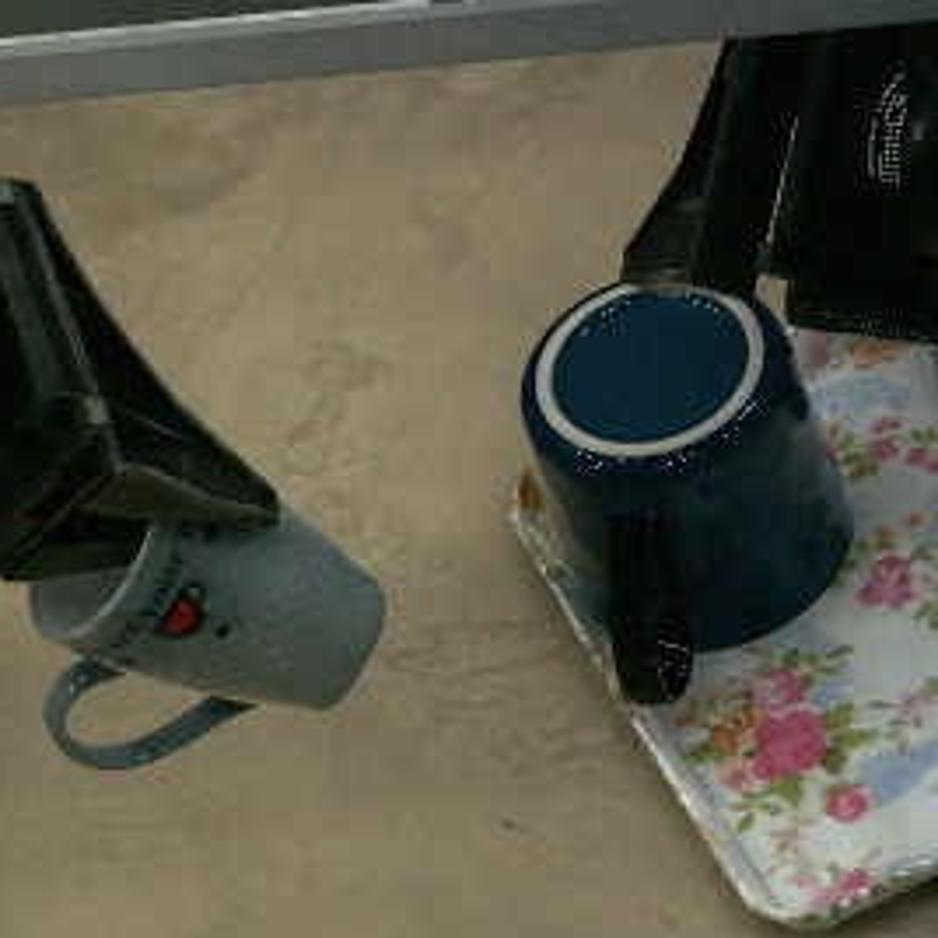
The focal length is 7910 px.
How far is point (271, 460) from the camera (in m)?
2.529
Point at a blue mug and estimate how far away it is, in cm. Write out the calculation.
Location: (624, 421)
Endpoints: (605, 287), (756, 640)
Apparent span = √((756 - 605)² + (640 - 287)²) = 384 px
Real span ≈ 11.7 cm
Distance from the camera = focal length × real span / apparent span = 7910 × 11.7 / 384 = 241.0 cm
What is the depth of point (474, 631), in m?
2.459
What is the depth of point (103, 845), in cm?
245.5
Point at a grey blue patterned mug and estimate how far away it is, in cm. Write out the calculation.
Location: (260, 638)
Endpoints: (70, 667), (374, 577)
Apparent span = √((374 - 70)² + (667 - 577)²) = 317 px
Real span ≈ 9.2 cm
Distance from the camera = focal length × real span / apparent span = 7910 × 9.2 / 317 = 229.6 cm
